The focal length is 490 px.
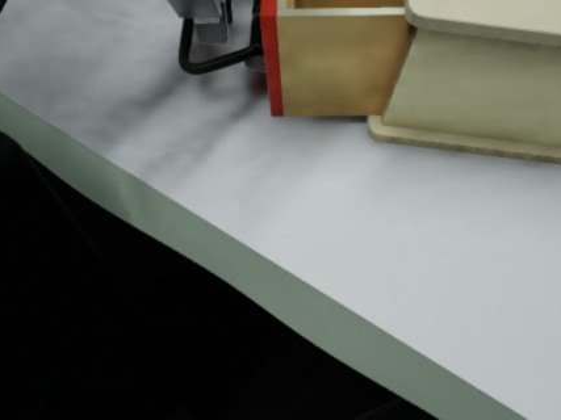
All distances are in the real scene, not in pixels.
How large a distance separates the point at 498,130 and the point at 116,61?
0.28m

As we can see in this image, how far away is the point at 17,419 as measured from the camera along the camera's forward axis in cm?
39.3

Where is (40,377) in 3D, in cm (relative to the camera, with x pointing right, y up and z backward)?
(-19.7, -13.7, -40.6)

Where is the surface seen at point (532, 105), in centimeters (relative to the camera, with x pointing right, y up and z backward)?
(16.2, 6.7, -31.0)

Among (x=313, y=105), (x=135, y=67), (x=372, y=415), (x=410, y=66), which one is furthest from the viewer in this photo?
(x=372, y=415)

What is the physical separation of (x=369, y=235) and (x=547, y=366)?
128 millimetres

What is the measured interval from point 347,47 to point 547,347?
215 millimetres

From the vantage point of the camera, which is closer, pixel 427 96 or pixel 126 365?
pixel 427 96

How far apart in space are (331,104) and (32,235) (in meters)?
0.21

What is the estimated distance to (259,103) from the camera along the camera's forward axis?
1.185 feet

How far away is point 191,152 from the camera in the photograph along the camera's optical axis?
0.34m

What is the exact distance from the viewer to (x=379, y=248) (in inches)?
12.25

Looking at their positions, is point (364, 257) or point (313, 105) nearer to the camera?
point (364, 257)

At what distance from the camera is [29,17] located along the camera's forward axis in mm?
389

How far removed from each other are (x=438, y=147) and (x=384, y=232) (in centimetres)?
8.0

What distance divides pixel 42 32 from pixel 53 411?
0.33m

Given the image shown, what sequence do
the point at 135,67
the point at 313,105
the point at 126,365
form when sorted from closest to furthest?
the point at 313,105 < the point at 135,67 < the point at 126,365

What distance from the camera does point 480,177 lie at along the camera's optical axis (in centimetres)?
34.0

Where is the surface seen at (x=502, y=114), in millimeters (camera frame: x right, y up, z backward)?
(147, 63, -321)

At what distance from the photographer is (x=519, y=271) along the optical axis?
30.9 cm

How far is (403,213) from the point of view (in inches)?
12.76

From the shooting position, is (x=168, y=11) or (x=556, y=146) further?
(x=168, y=11)

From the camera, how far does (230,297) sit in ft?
3.46
